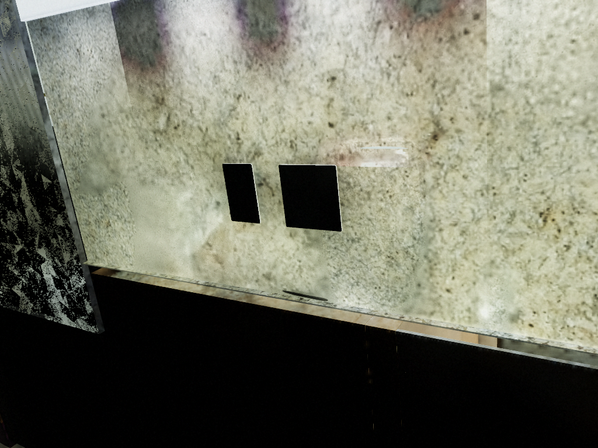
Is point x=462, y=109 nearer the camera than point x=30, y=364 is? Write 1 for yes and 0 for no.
1

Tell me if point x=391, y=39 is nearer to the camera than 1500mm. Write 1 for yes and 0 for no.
1

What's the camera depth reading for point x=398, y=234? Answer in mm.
about 847mm

